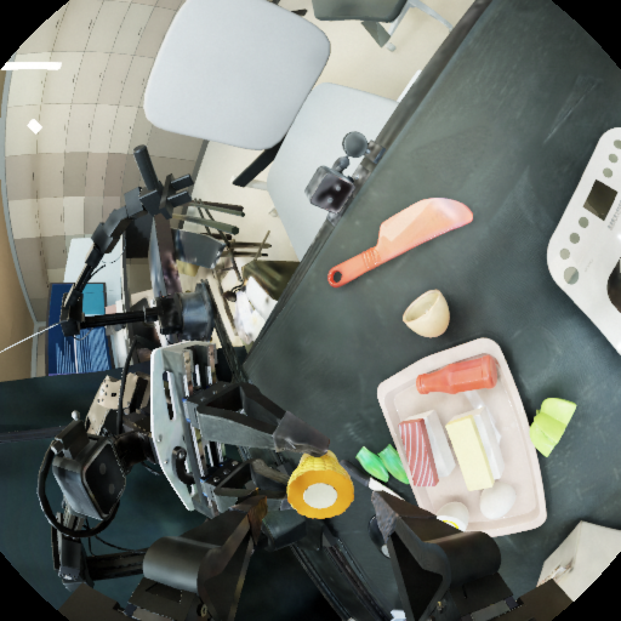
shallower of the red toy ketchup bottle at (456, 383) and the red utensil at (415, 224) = the red toy ketchup bottle
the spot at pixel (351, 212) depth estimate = 0.314 meters
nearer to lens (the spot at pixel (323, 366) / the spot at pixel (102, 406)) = the spot at pixel (102, 406)
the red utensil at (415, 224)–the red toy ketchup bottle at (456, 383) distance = 0.157 meters
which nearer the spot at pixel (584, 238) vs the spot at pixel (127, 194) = the spot at pixel (584, 238)
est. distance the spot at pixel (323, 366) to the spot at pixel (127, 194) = 0.444 meters
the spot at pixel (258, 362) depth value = 0.511 meters
